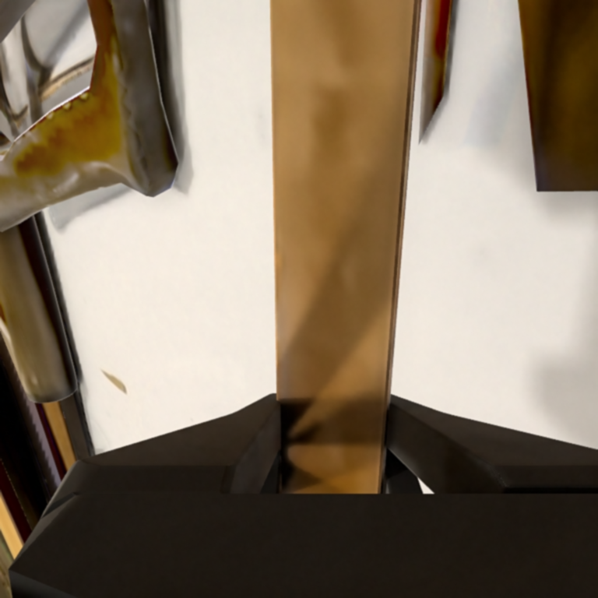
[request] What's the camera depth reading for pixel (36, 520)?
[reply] About 475 millimetres
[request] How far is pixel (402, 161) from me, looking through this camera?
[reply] About 102 millimetres
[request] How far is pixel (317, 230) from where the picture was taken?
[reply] About 111 millimetres
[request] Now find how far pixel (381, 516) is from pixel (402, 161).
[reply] About 59 millimetres
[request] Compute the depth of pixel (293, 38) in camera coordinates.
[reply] About 99 millimetres
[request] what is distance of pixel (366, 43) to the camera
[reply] About 96 millimetres
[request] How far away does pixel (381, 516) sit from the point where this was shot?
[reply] About 62 millimetres
